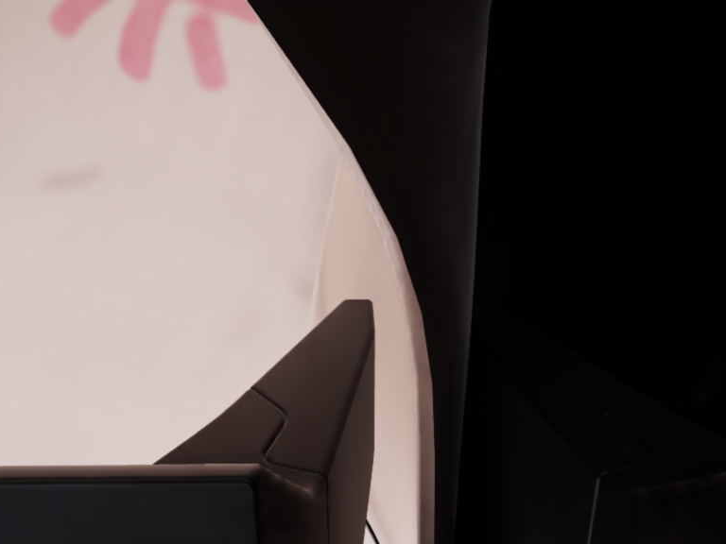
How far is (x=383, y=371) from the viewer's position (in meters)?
0.13

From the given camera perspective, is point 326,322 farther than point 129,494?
Yes

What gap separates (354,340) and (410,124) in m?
0.04

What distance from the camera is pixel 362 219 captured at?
0.15 metres

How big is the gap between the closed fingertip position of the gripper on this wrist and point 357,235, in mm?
39

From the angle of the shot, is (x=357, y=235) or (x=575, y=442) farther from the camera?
(x=357, y=235)

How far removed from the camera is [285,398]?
76 mm

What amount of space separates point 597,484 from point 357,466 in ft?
0.10

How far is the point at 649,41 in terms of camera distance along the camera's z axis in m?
0.17

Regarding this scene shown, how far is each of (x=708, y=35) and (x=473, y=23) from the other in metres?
0.12

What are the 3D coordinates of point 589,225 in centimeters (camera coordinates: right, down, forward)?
(5.5, -1.1, 19.1)

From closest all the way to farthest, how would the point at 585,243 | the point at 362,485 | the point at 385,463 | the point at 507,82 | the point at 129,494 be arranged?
the point at 129,494 < the point at 362,485 < the point at 385,463 < the point at 507,82 < the point at 585,243

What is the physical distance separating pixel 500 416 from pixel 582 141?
0.11 meters

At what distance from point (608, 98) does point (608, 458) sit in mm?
130

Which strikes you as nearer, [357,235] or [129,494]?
[129,494]

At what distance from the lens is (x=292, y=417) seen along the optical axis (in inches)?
2.84

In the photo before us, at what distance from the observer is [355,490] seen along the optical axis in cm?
8.3

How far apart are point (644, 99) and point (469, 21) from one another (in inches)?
4.76

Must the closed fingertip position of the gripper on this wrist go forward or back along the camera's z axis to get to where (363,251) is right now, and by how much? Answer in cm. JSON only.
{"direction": "forward", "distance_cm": 3.0}

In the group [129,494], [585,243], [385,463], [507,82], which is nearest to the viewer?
[129,494]

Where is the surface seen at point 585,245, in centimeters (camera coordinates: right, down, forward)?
(5.4, -0.7, 19.3)

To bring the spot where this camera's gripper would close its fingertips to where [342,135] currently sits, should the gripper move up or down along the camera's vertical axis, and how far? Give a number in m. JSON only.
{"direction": "up", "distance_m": 0.018}

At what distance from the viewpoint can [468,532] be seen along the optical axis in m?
0.16

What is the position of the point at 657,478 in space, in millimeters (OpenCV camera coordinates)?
(23, 16, 61)

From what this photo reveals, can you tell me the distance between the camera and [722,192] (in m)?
0.17

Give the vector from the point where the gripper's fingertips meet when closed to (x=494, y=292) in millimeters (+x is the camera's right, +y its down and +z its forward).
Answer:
(25, -4, 74)

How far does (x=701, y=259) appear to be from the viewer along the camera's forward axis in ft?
0.59
